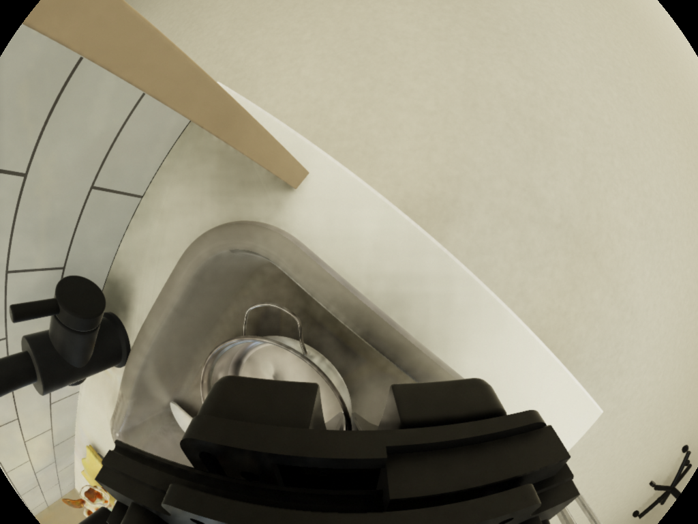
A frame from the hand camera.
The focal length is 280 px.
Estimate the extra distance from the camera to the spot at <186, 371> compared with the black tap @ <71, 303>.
3.9 in
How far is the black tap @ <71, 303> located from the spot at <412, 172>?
31.4 in
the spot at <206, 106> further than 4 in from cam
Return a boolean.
False
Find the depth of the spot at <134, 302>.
5.0 in
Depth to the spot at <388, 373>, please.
6.8 in
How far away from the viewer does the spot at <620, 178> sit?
25.7 in
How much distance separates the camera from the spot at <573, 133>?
26.7 in
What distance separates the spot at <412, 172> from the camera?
30.0 in
